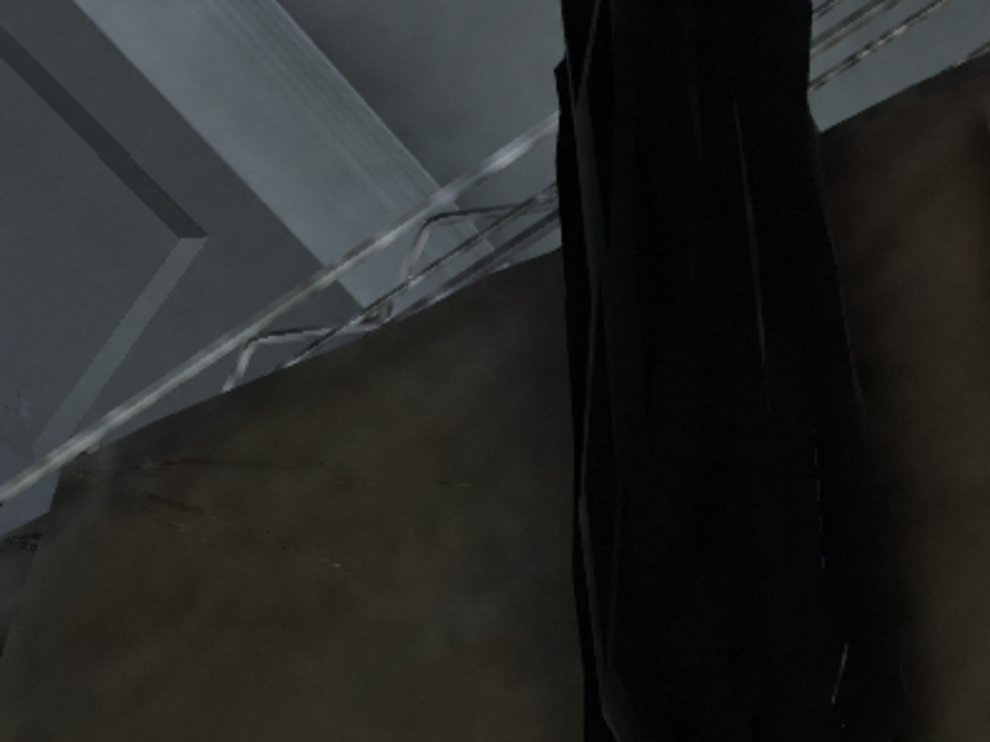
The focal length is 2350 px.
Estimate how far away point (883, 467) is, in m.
0.484
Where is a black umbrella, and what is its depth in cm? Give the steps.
Location: (667, 41)
Edge pixels: (569, 355), (846, 334)
Apparent size = sqrt((846 - 569)^2 + (355 - 334)^2) = 278 px
Real size: about 5.9 cm
Distance from the camera = focal length * real size / apparent size = 2350 * 5.9 / 278 = 49.9 cm
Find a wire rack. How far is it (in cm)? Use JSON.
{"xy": [447, 196], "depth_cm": 69.6}
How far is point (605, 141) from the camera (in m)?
0.534
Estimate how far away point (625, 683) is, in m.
0.419
